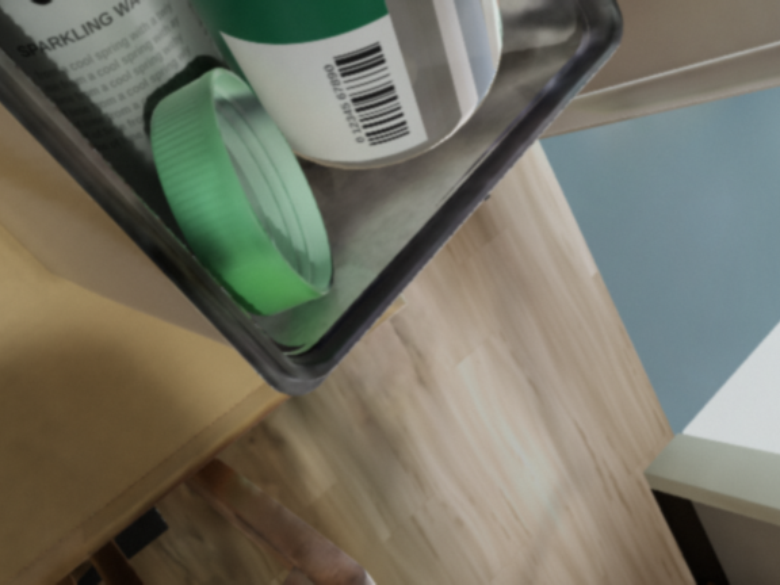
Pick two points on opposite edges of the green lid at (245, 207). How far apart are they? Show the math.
Actual size: about 5.7 cm
Edges: (184, 86), (295, 307)
Size in the image = sqrt((295 - 184)^2 + (307 - 86)^2) = 247 px
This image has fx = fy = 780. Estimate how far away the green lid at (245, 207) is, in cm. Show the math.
Depth = focal length * actual size / size in the image = 780 * 5.7 / 247 = 18.0 cm
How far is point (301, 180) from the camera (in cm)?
22.2
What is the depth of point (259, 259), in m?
0.172
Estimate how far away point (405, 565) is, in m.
1.544
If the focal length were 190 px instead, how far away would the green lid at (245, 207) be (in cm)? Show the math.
Depth = focal length * actual size / size in the image = 190 * 5.7 / 247 = 4.4 cm
